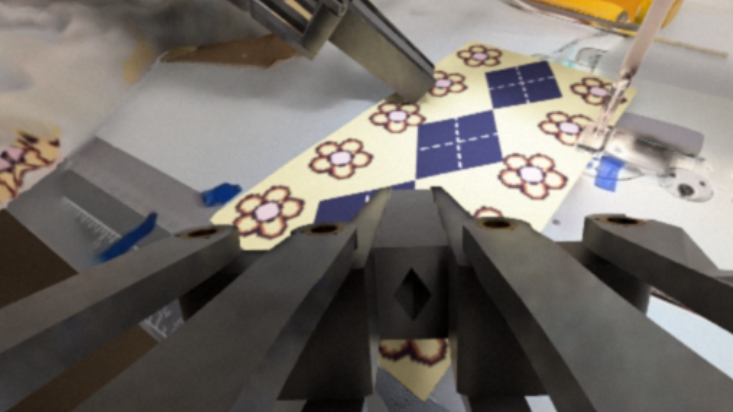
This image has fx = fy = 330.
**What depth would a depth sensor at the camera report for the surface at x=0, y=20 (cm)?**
21.1 cm

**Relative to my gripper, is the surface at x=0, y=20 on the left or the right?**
left

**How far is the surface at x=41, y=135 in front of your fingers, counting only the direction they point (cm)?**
7.4 cm

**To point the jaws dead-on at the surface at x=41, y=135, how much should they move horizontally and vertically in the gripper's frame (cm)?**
20.4 cm to the left and 2.7 cm up

